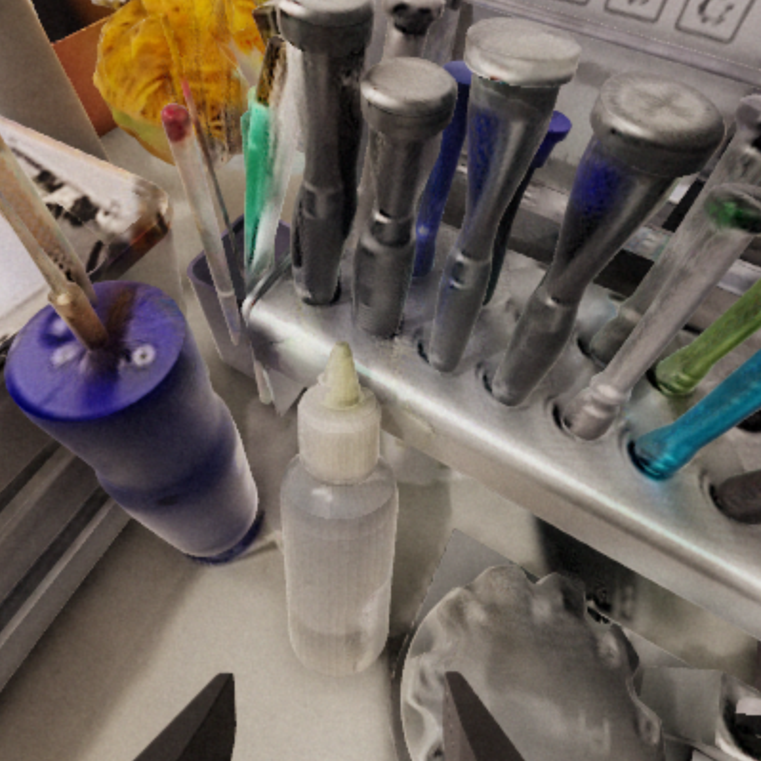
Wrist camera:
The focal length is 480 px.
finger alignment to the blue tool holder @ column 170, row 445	left 4 centimetres, up 4 centimetres
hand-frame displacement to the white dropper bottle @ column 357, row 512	right 0 centimetres, up 2 centimetres, forward 4 centimetres
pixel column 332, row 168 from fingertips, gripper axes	left 0 centimetres, up 11 centimetres, forward 3 centimetres
